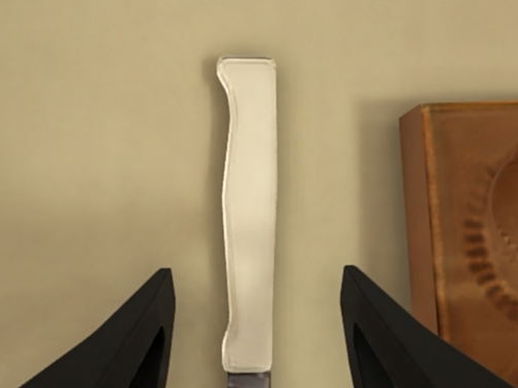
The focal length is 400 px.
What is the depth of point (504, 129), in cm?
12.6
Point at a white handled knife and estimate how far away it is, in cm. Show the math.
Pixel: (254, 215)
Endpoints: (224, 338), (271, 337)
Size in the image = sqrt((271 - 224)^2 + (338 - 337)^2) = 47 px
True size ≈ 1.5 cm
Distance from the camera = focal length * true size / size in the image = 400 * 1.5 / 47 = 12.8 cm
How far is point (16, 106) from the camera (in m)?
0.145
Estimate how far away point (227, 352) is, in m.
0.128
